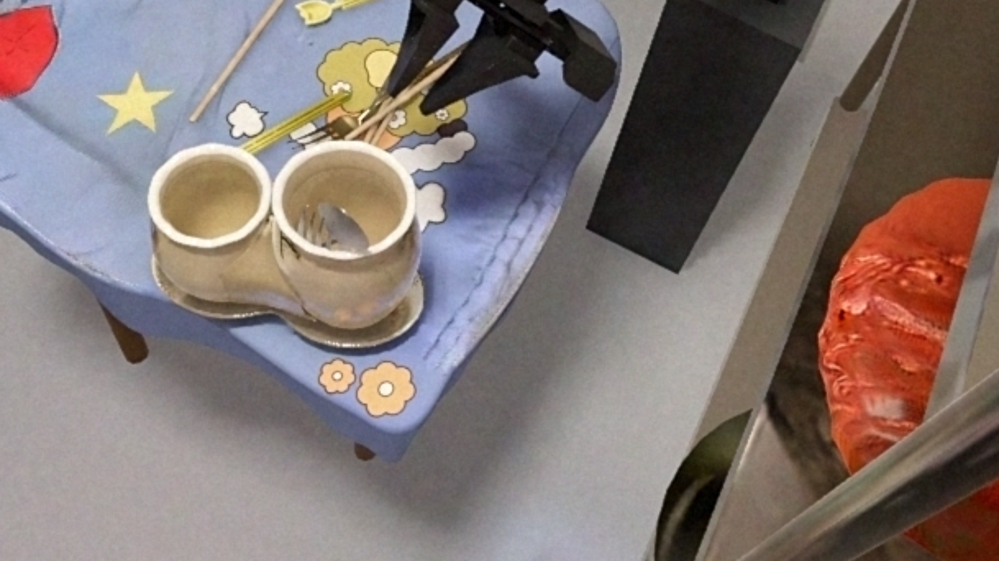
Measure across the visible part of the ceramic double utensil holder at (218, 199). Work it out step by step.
Real size ≈ 17.6 cm
Opposite edges: (149, 234), (421, 234)
Apparent size = 421 - 149 = 272 px
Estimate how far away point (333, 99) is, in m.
0.913
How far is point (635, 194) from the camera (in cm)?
137.8
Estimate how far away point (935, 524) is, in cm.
81.4
